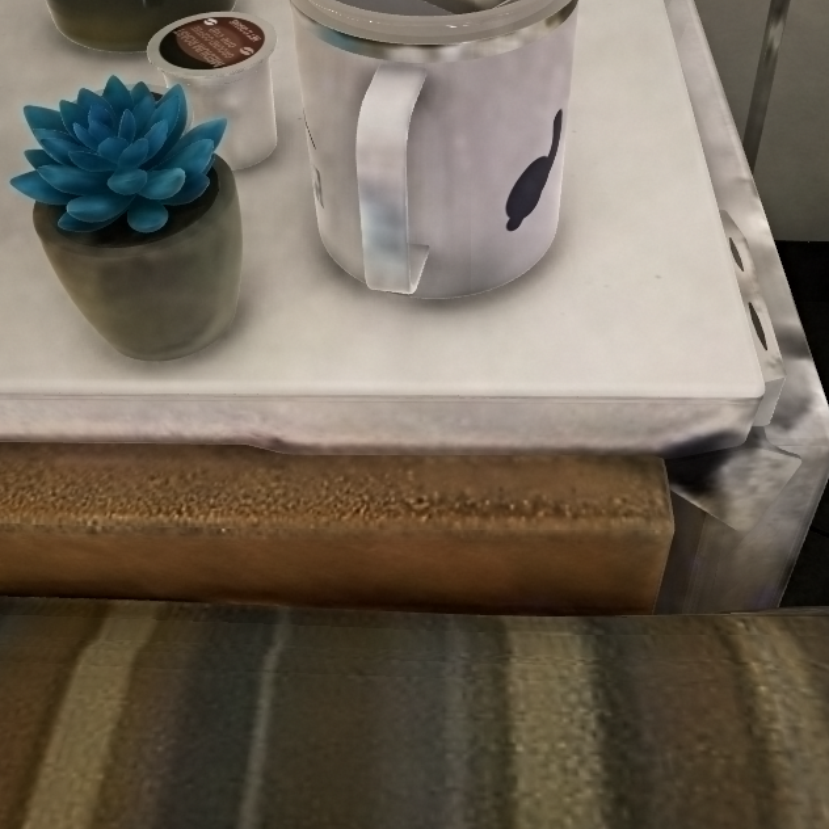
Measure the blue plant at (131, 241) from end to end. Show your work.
True span ~ 8.6 cm
Opposite edges: (107, 82), (150, 360)
Span in the image = sqrt((150 - 107)**2 + (360 - 82)**2) = 281 px
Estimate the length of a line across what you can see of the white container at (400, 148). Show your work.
True span ~ 8.3 cm
Opposite edges: (308, 151), (565, 143)
Span in the image = sqrt((565 - 308)**2 + (151 - 143)**2) = 257 px
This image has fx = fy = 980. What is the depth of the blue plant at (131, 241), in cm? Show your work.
Distance = focal length * true span / span in the image = 980 * 8.6 / 281 = 30.0 cm
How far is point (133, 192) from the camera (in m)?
0.274
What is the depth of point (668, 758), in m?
0.274
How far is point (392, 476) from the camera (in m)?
0.333
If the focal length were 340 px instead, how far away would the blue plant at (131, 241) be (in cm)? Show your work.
Distance = focal length * true span / span in the image = 340 * 8.6 / 281 = 10.4 cm
